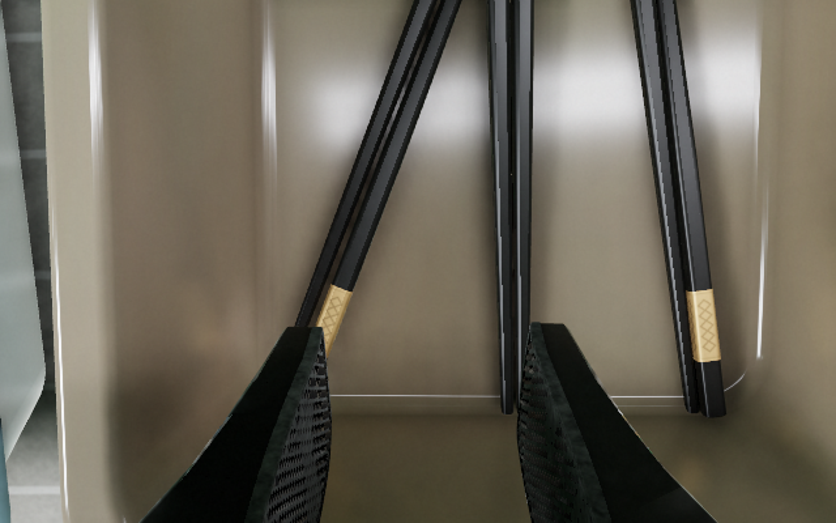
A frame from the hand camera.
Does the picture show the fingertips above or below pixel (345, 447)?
Above.

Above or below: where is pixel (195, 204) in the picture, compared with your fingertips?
Above.

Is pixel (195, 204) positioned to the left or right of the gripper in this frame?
Left.

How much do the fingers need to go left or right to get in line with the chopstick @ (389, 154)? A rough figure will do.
1 cm left.

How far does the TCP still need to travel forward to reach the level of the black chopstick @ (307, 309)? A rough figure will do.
11 cm.

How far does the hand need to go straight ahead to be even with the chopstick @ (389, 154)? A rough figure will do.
13 cm.

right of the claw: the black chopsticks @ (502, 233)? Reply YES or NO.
YES.

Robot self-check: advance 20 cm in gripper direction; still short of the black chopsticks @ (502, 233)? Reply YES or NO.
NO.

